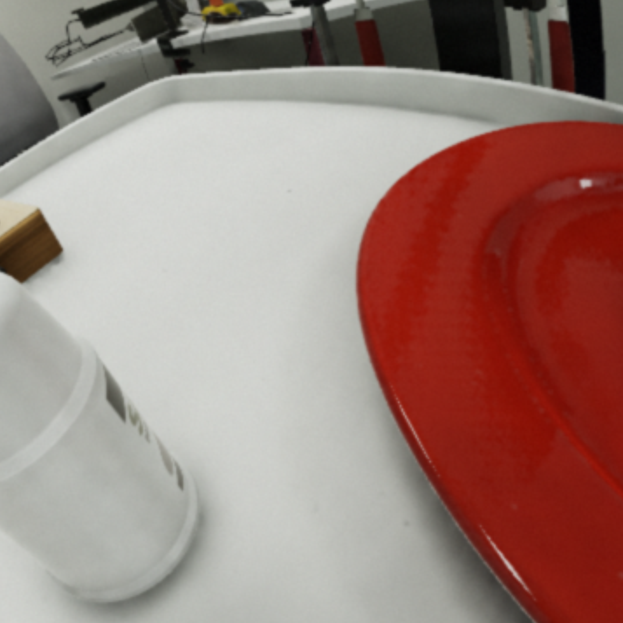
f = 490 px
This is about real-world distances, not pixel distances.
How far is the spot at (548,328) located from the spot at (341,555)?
roughly 88 mm

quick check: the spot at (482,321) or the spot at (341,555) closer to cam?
the spot at (341,555)

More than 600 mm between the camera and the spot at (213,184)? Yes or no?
no

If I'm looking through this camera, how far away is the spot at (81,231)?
roughly 250 mm

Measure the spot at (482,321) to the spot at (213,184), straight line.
roughly 180 mm

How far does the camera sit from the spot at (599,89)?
roughly 902 mm

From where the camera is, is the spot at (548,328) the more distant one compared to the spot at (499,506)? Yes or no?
yes

